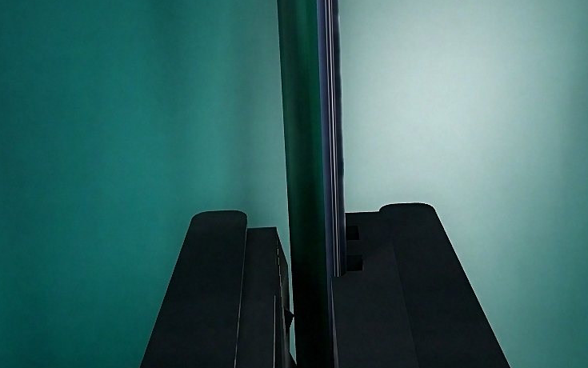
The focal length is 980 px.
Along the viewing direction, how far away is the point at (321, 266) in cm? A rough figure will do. roughly 6 cm
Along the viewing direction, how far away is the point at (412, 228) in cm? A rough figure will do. roughly 6 cm
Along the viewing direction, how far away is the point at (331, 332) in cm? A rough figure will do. roughly 6 cm
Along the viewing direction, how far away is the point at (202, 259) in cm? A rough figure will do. roughly 6 cm
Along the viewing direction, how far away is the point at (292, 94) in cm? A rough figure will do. roughly 6 cm
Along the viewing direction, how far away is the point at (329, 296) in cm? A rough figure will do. roughly 6 cm
